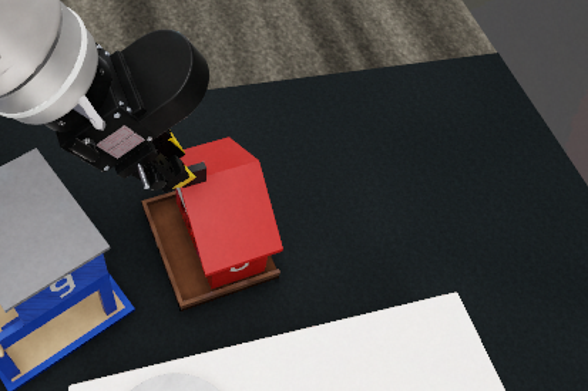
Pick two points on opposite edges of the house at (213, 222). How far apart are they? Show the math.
Real span ≈ 17.6 cm
Opposite edges: (188, 148), (237, 291)
Span in pixels = √((237 - 188)² + (291 - 148)²) = 151 px
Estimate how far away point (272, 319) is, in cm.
72.3
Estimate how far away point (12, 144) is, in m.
0.836
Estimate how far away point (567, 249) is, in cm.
79.8
